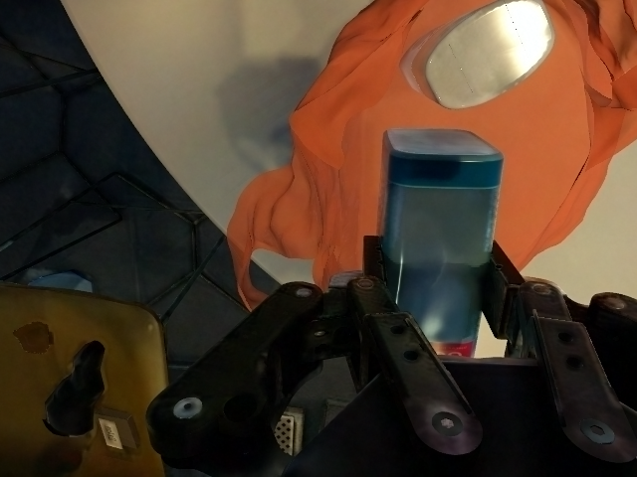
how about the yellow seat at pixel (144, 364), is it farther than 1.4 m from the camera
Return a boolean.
false
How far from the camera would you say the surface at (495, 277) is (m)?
0.140
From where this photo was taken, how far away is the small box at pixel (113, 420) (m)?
0.873
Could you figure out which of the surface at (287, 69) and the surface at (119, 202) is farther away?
surface at (119, 202)
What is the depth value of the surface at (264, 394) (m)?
0.085
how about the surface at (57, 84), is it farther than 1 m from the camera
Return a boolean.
true
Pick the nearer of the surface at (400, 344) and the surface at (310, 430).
surface at (400, 344)
